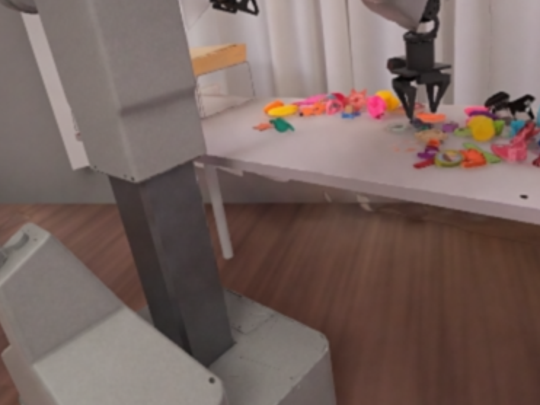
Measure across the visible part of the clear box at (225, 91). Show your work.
Physical span ≈ 11.8 cm
Edge pixels: (219, 70), (230, 107)
Apparent span = √((230 - 219)² + (107 - 70)²) = 39 px
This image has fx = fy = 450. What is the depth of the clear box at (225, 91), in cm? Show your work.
Distance = focal length × physical span / apparent span = 450 × 11.8 / 39 = 136.2 cm
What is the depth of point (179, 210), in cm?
84.6
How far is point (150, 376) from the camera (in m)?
0.74
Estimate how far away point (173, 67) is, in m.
0.75
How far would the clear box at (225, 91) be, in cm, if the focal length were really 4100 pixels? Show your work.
Distance = focal length × physical span / apparent span = 4100 × 11.8 / 39 = 1240.5 cm
